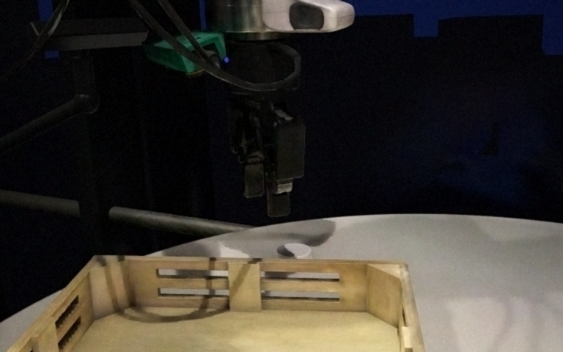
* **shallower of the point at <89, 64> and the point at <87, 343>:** point at <87, 343>
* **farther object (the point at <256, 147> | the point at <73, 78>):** point at <73, 78>
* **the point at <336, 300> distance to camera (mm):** 632
